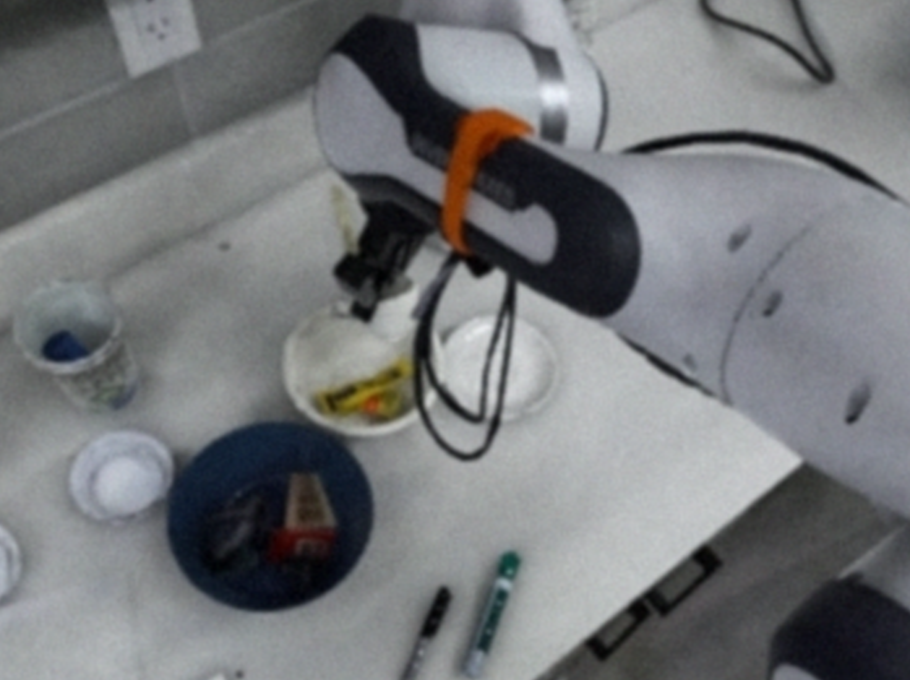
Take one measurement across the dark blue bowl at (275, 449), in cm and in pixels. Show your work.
Physical size ~ 17.6 cm
Edge pixels: (167, 517), (372, 517)
Apparent size = 372 - 167 = 205 px
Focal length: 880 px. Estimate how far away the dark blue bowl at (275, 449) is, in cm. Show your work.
Depth = focal length * physical size / apparent size = 880 * 17.6 / 205 = 75.6 cm
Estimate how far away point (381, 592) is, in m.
0.81
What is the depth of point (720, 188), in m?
0.37
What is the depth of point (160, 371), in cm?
88.8
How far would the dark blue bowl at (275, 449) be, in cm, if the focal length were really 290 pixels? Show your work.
Depth = focal length * physical size / apparent size = 290 * 17.6 / 205 = 24.9 cm
